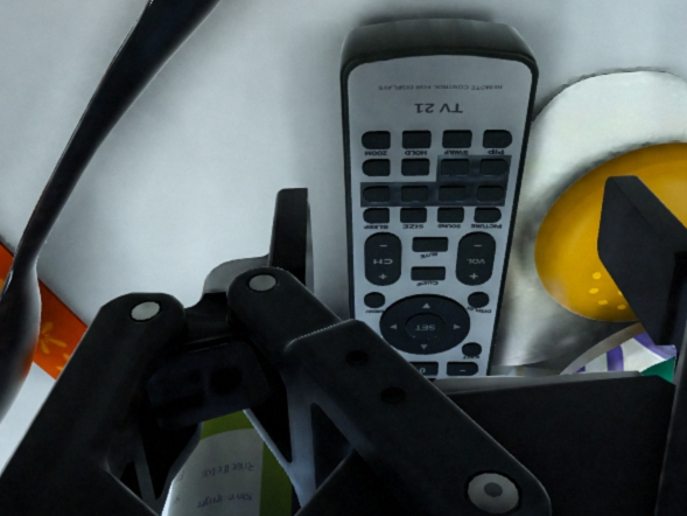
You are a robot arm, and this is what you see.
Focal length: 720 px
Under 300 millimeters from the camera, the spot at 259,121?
yes

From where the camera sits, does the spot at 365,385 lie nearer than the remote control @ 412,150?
yes

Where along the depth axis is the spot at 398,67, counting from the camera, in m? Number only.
0.17

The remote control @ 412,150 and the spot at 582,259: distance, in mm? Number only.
73

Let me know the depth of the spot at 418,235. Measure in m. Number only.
0.21

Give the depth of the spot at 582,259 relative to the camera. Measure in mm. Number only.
223

